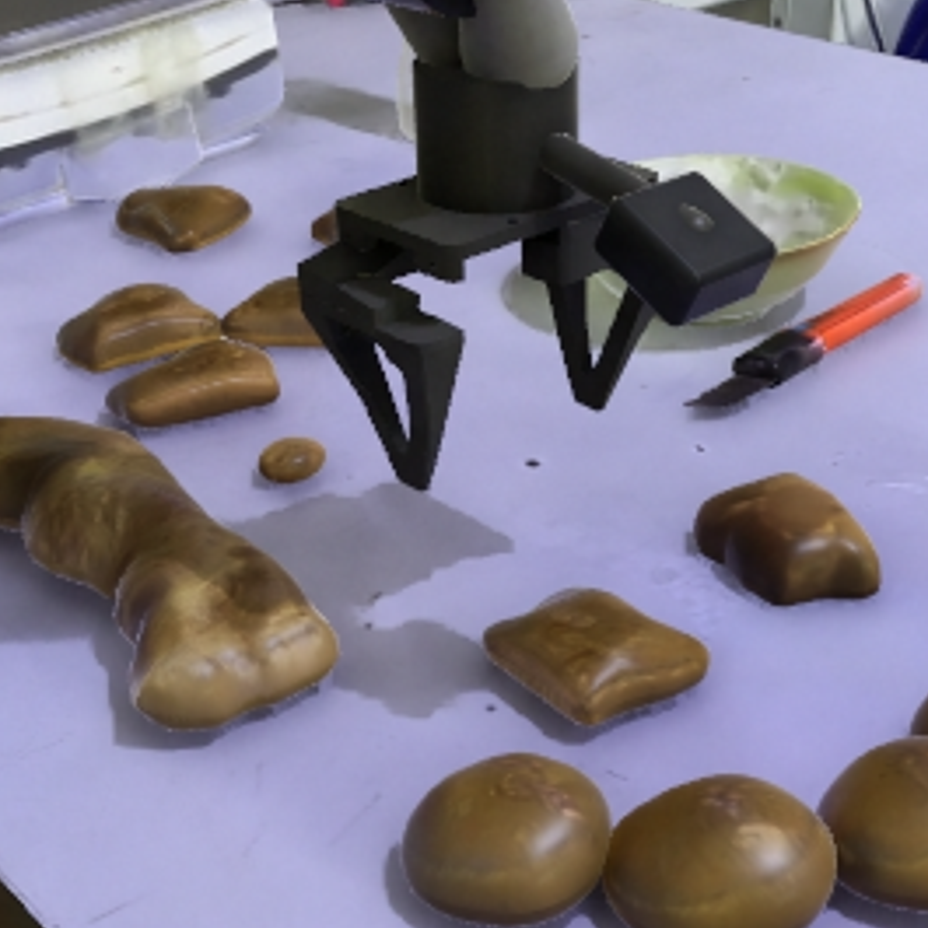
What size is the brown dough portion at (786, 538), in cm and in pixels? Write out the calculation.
True span ≈ 7.0 cm
Endpoints: (697, 545), (868, 533)
Span in pixels = √((868 − 697)² + (545 − 533)²) = 171 px
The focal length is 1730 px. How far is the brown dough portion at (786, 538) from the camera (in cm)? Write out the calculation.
Depth = focal length × true span / span in pixels = 1730 × 7.0 / 171 = 70.8 cm
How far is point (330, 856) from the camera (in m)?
0.558
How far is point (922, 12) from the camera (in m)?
2.245
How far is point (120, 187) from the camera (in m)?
1.119
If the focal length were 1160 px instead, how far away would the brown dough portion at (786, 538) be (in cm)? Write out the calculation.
Depth = focal length × true span / span in pixels = 1160 × 7.0 / 171 = 47.5 cm
